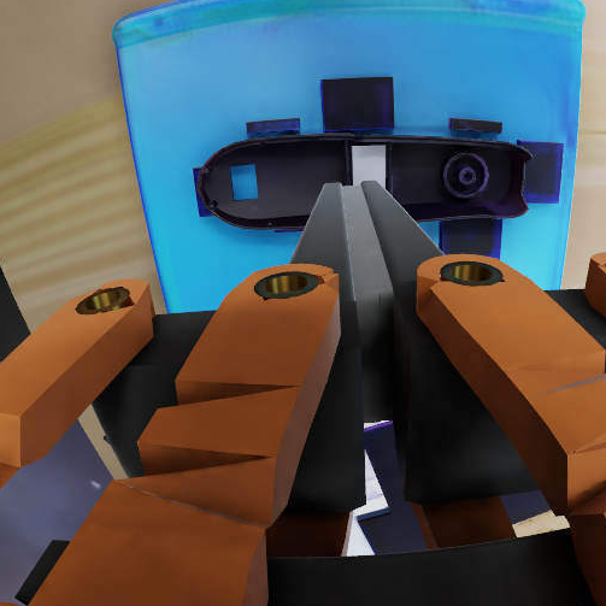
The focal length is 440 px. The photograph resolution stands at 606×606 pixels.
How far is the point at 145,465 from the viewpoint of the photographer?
23 millimetres

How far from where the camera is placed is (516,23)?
108 millimetres

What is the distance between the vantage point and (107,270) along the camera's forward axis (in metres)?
0.170

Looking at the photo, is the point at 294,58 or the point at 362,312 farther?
the point at 294,58

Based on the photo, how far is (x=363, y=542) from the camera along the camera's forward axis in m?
0.249

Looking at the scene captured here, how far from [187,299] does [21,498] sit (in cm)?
172.7

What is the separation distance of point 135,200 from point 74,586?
0.162m

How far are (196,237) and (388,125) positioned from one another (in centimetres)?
7.4

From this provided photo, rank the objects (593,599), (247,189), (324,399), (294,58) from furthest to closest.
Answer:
(247,189), (294,58), (324,399), (593,599)

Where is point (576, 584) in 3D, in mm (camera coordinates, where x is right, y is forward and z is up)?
(14, 16, -14)

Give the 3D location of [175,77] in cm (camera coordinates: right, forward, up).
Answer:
(-4.1, 12.6, 7.2)

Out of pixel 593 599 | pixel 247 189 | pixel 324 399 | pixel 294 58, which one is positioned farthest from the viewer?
pixel 247 189

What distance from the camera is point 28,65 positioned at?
132 millimetres

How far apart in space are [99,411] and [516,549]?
4.1cm

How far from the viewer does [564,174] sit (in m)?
0.129

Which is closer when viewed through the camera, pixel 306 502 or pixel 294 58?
pixel 306 502

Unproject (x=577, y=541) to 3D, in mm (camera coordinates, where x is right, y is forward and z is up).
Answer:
(14, 17, -12)

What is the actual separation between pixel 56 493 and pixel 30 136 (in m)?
1.584

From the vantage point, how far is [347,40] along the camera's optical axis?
11.7 centimetres

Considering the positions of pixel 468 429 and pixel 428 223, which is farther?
pixel 428 223

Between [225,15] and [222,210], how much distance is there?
0.063m

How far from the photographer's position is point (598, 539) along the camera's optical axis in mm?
15

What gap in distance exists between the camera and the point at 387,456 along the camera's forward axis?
211mm
